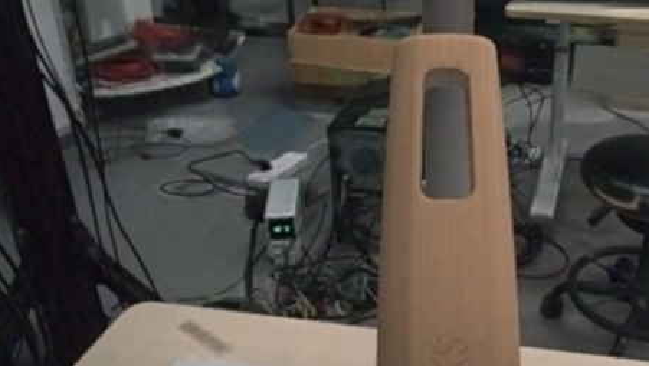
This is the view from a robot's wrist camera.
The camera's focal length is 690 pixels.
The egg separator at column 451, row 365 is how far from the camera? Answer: 103 mm
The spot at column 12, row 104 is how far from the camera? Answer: 1253 mm
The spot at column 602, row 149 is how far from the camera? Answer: 1309 mm
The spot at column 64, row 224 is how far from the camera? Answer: 1392 mm
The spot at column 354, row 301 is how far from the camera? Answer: 1601 mm
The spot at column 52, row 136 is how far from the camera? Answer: 1333 mm
